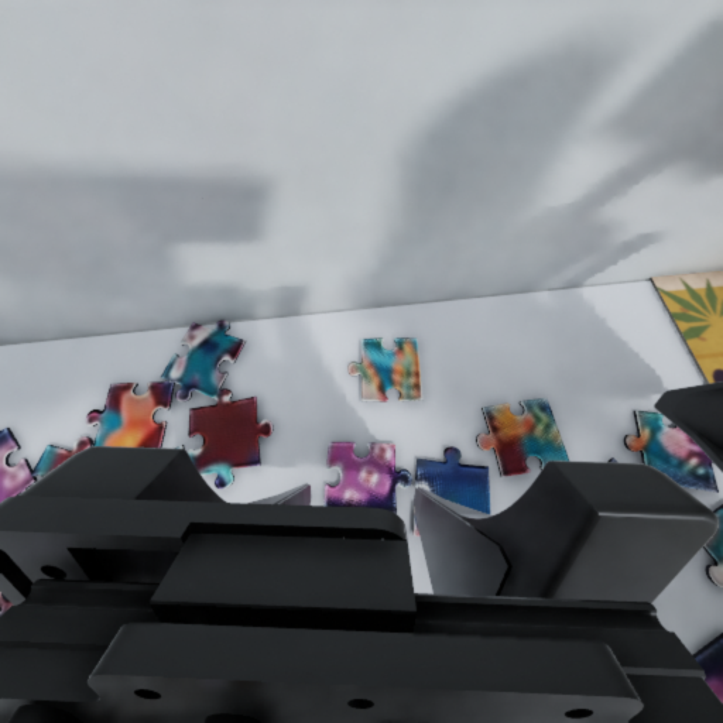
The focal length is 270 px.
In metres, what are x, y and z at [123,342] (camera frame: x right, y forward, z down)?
(-0.180, 0.201, -0.014)

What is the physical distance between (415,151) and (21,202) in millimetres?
158

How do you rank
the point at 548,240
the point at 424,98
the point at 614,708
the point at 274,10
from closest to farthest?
the point at 614,708 → the point at 274,10 → the point at 424,98 → the point at 548,240

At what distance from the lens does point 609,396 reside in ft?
0.621

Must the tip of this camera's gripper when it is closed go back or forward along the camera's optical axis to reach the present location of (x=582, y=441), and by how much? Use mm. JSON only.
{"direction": "forward", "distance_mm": 30}

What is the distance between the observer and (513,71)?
0.085 m

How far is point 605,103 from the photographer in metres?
0.097

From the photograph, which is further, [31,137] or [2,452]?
[2,452]

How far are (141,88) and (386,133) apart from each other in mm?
76

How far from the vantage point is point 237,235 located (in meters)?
0.133

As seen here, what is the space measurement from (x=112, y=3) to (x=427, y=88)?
85 millimetres

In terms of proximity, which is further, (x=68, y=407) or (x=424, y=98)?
(x=68, y=407)

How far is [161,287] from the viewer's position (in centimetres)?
16.3

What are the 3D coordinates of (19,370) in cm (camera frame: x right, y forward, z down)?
(-24.9, 19.4, 0.7)

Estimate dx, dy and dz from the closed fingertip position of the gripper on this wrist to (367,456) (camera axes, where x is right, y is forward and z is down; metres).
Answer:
(0.004, 0.024, -0.011)

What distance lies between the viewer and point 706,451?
0.410ft

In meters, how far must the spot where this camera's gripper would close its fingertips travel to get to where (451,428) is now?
0.074

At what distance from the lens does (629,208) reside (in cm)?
14.6

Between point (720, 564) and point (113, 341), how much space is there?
0.421 metres

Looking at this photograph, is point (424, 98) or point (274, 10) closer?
point (274, 10)

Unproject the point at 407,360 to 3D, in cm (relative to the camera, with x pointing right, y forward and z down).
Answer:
(3.4, 19.5, -0.1)

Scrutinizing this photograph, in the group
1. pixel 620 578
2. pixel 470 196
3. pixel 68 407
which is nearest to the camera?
pixel 620 578

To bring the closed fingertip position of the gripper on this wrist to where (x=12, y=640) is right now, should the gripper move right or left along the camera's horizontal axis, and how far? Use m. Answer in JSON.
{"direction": "left", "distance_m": 0.040}

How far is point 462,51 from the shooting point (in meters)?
0.079

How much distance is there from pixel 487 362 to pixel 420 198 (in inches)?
4.91

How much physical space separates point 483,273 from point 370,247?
89 millimetres

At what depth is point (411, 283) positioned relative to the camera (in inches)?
7.43
